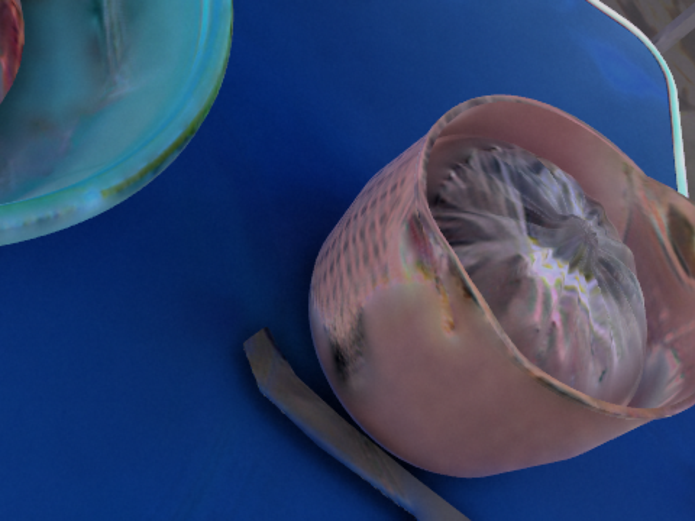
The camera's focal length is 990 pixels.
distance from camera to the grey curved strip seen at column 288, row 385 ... 0.456 metres
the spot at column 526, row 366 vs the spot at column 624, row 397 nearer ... The spot at column 526, row 366
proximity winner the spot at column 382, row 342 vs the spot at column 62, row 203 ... The spot at column 62, row 203
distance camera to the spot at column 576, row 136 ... 0.508 metres
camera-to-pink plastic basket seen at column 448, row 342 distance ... 0.402 metres
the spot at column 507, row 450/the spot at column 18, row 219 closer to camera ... The spot at column 18, row 219
